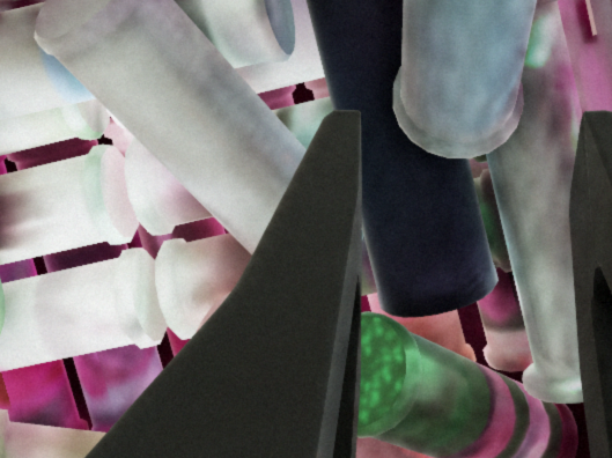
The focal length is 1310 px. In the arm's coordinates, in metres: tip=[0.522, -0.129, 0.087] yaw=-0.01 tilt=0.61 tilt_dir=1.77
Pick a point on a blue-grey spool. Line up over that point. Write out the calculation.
Blue-grey spool: pixel (466, 58)
Going straight down, the gripper lands at: (484, 107)
Error right in the image ≈ -0.001 m
Error up in the image ≈ 0.007 m
Image right, in the arm's axes = (cos(yaw), sin(yaw)) = (cos(-0.01), sin(-0.01)) = (1.000, -0.010)
Image up, in the arm's axes = (-sin(yaw), cos(yaw)) = (0.010, 1.000)
Move = error right × image right + error up × image up = -0.001 × (1.000, -0.010) + 0.007 × (0.010, 1.000) = (-0.001, 0.007) m
New position = tip + move = (0.522, -0.129) + (-0.001, 0.007) = (0.521, -0.122) m
Length of the move = √((-0.001)² + 0.007²) = 0.007 m
Already lined up (within 0.02 m)? 0.007 < 0.02, so yes
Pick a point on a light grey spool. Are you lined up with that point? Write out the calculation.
Light grey spool: pixel (227, 163)
Going straight down, the gripper lands at: (484, 107)
Error right in the image ≈ -0.034 m
Error up in the image ≈ -0.009 m
Image right, in the arm's axes = (cos(yaw), sin(yaw)) = (cos(-0.01), sin(-0.01)) = (1.000, -0.010)
Image up, in the arm's axes = (-sin(yaw), cos(yaw)) = (0.010, 1.000)
Move = error right × image right + error up × image up = -0.034 × (1.000, -0.010) + (-0.009) × (0.010, 1.000) = (-0.034, -0.009) m
New position = tip + move = (0.522, -0.129) + (-0.034, -0.009) = (0.488, -0.138) m
Length of the move = √((-0.034)² + (-0.009)²) = 0.035 m
Lined up (within 0.02 m)? 0.035 ≥ 0.02, so no
